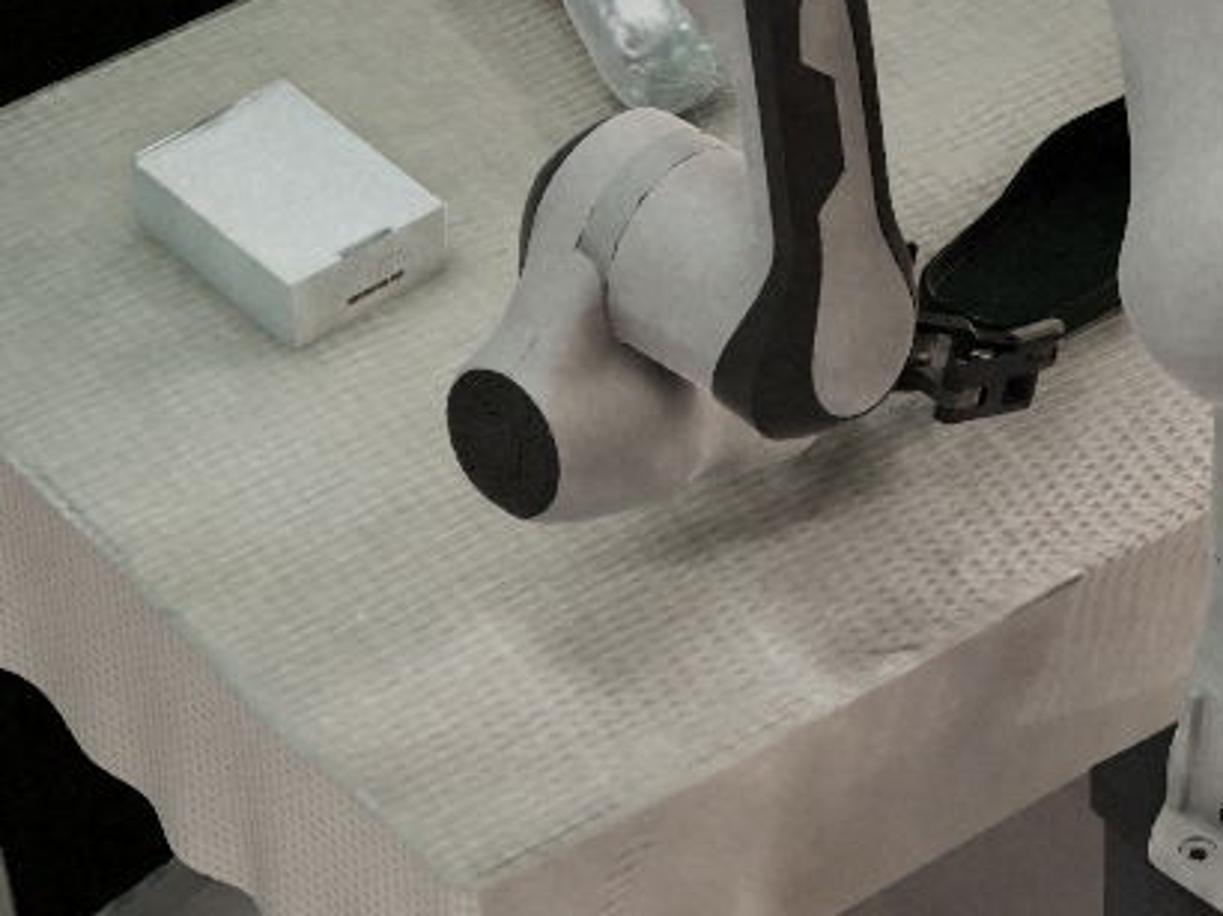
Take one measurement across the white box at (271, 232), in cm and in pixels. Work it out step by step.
Real size ≈ 10.3 cm
Edges: (223, 291), (354, 134)
Size in the image = √((354 - 223)² + (291 - 134)²) = 204 px
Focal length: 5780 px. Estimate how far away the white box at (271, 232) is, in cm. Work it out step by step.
Distance from the camera = focal length · real size / size in the image = 5780 · 10.3 / 204 = 291.8 cm
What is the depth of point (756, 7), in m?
2.349
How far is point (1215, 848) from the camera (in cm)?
245.5
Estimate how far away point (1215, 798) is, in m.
2.448
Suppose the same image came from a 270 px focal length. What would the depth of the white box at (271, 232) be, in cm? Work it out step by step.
Distance from the camera = focal length · real size / size in the image = 270 · 10.3 / 204 = 13.6 cm
